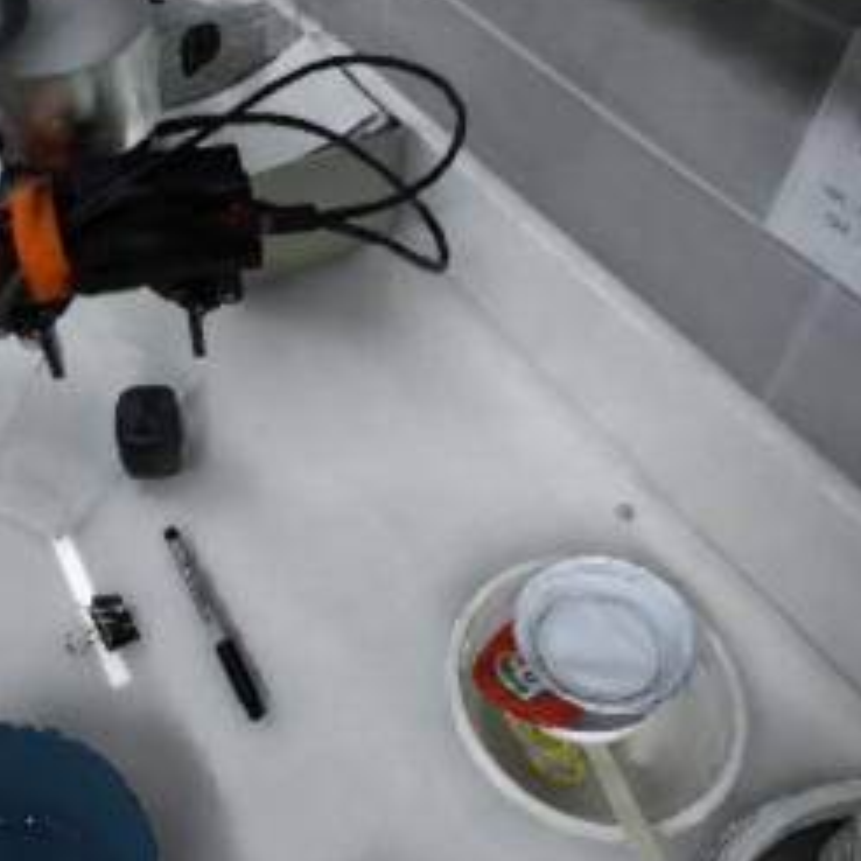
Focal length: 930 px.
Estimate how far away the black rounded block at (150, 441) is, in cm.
62.0
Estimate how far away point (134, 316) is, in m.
0.741
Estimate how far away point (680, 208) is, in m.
0.542
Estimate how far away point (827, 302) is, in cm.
48.0
